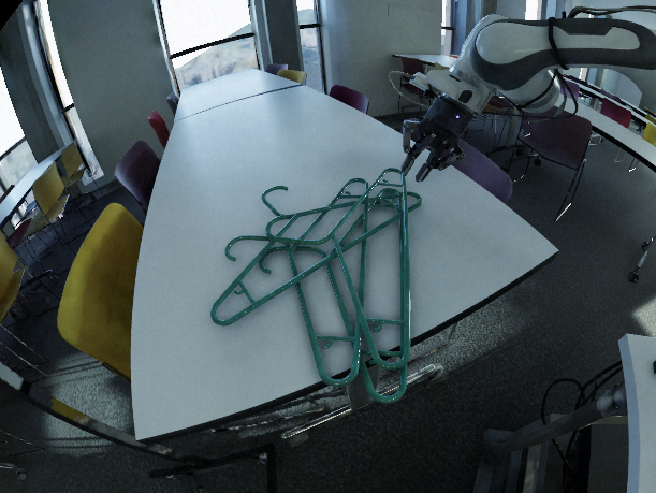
Not the pixel distance, the real one: how far is the green hanger @ x=407, y=280 from the clothes rack @ x=272, y=453? [centimeters] Answer: 71.4 centimetres.
For this image, determine the depth of the clothes rack @ x=272, y=453. [centimeters] Answer: 69.2 centimetres.
How much distance separates the camera from the green hanger @ x=407, y=280? [centimeters] Answer: 37.5 centimetres.
What's nearer the camera in this picture, the spot at pixel x=62, y=407 or the spot at pixel x=425, y=83? Answer: The spot at pixel x=62, y=407.
As seen in the photo, which lies farther from the camera: the spot at pixel x=311, y=235 or the spot at pixel x=230, y=350? Answer: The spot at pixel x=311, y=235.
The spot at pixel x=203, y=249 is how far from the camera? [centimeters] Answer: 50.0 centimetres.
